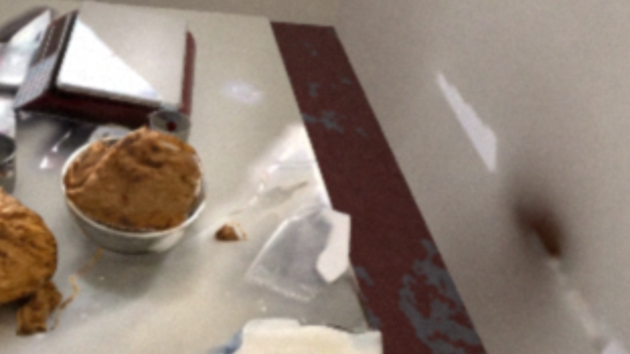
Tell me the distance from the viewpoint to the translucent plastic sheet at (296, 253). approx. 1.31 m
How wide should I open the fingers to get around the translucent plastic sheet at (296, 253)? approx. 0.14 m
